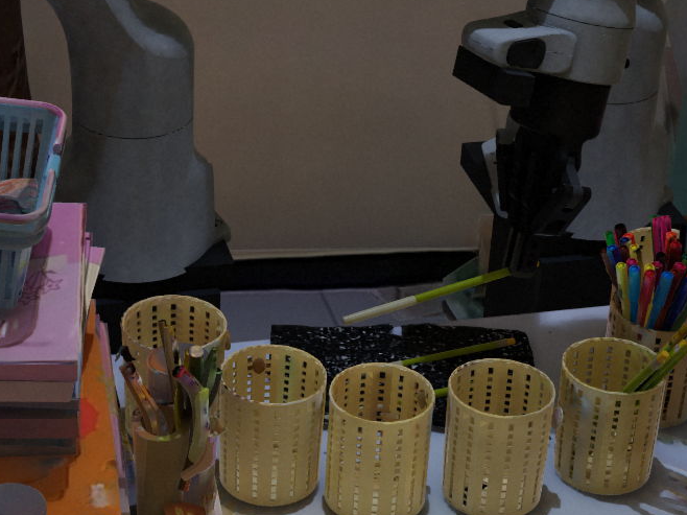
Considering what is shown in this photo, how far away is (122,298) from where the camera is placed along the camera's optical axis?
1.817 m

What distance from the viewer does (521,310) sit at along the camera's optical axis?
1.985m

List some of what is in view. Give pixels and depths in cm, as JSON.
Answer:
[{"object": "blue basket", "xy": [52, 145], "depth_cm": 145.8}, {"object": "yellow-green stick", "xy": [356, 315], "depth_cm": 158.7}, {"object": "yellow basket", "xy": [274, 434], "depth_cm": 151.7}]

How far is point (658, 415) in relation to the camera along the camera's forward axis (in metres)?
1.579

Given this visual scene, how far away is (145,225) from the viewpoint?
1.787 metres

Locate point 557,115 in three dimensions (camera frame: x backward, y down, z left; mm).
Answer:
(-1559, -113, -169)

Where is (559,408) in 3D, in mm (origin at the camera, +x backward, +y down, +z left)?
(-1544, 119, -169)

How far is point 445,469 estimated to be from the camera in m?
1.567

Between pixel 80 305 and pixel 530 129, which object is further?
pixel 530 129

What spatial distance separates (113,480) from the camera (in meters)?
1.466

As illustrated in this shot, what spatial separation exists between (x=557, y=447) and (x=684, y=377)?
13.5 centimetres

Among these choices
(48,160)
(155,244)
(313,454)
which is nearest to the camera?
(48,160)

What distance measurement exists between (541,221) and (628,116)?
32.9 centimetres

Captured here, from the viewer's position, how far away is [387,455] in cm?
150.2

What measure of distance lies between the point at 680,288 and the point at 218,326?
37.7 centimetres

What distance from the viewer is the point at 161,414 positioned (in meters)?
1.461

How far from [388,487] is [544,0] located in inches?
15.72
